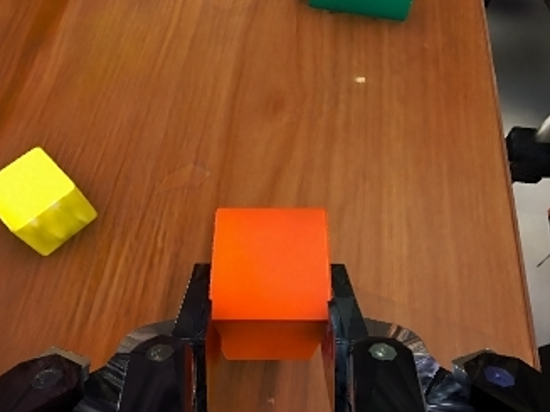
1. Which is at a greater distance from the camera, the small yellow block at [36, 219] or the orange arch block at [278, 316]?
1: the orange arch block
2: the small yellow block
2: the small yellow block
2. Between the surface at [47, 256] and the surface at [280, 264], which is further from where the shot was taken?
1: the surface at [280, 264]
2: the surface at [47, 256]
2: the surface at [47, 256]
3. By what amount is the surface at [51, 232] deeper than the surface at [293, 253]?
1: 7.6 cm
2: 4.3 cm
1: 7.6 cm
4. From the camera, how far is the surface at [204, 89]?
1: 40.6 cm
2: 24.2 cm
2: 24.2 cm
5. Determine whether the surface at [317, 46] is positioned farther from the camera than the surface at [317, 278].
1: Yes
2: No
1: Yes
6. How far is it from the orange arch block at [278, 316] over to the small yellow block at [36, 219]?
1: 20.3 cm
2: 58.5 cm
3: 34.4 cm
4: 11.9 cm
4: 11.9 cm
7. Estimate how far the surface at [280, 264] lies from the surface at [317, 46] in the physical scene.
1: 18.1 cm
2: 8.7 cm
1: 18.1 cm
